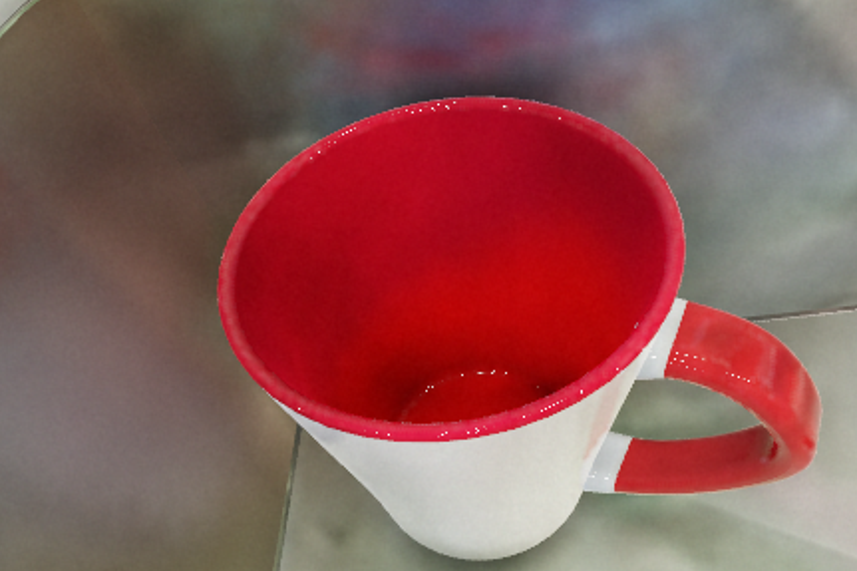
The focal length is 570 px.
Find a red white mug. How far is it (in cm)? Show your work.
Pixel: (545, 265)
Edges: (346, 127), (617, 493)
Size in the image = sqrt((617 - 346)^2 + (493 - 127)^2) = 455 px
Real size: about 12.2 cm
Depth = focal length * real size / size in the image = 570 * 12.2 / 455 = 15.3 cm
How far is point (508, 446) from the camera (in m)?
0.09
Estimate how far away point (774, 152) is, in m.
0.16
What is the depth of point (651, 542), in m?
0.18
